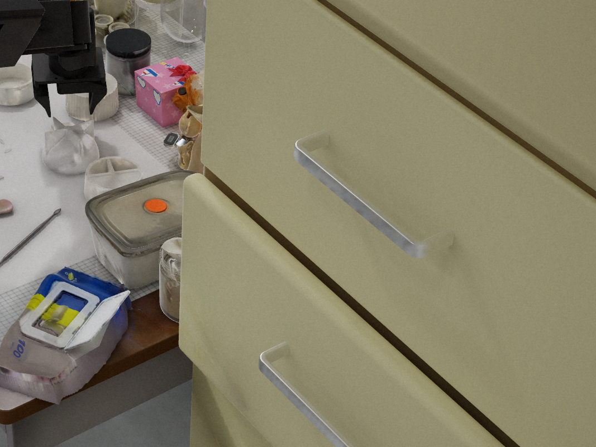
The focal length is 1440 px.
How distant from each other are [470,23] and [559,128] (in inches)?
6.46

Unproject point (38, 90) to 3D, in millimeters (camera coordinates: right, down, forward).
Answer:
(-375, -192, 2078)

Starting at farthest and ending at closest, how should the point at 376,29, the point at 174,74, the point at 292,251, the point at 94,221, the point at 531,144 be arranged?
the point at 174,74 → the point at 94,221 → the point at 292,251 → the point at 376,29 → the point at 531,144

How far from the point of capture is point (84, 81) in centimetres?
207.4

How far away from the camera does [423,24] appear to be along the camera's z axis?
125.5 cm

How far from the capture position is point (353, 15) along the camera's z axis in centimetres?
128.7

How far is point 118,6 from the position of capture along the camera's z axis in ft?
7.824

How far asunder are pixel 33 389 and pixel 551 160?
0.821 m

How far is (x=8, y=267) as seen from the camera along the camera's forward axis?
6.315ft

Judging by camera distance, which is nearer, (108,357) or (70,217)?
(108,357)

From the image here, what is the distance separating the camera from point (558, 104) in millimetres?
1171

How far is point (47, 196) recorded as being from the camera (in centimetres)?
205.0

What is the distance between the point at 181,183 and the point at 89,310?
9.60 inches

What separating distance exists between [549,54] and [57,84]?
3.312ft

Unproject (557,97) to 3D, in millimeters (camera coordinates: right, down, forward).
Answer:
(212, -103, 1180)

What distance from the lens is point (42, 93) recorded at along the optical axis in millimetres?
2075

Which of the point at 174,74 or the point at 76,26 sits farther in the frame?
the point at 174,74
